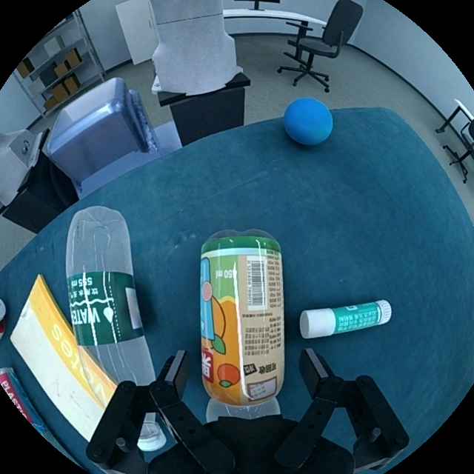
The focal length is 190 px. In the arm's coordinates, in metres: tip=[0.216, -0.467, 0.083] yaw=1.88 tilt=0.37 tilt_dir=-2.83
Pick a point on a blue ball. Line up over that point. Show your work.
Blue ball: pixel (305, 119)
Going straight down, the gripper lands at: (244, 349)
Gap right in the picture ≈ 0.070 m
Gap up in the picture ≈ 0.230 m
Picture right, in the arm's axes = (cos(yaw), sin(yaw)) = (cos(1.88), sin(1.88)) = (-0.304, 0.953)
Picture up, in the arm's axes = (-sin(yaw), cos(yaw)) = (-0.953, -0.304)
Move = gap right × picture right + gap up × picture up = 0.070 × (-0.304, 0.953) + 0.230 × (-0.953, -0.304) = (-0.240, -0.003) m
New position = tip + move = (0.216, -0.467) + (-0.240, -0.003) = (-0.024, -0.470) m
Distance to move = √((-0.240)² + (-0.003)²) = 0.240 m
Lined up before moving (within 0.02 m)? 0.240 ≥ 0.02, so no
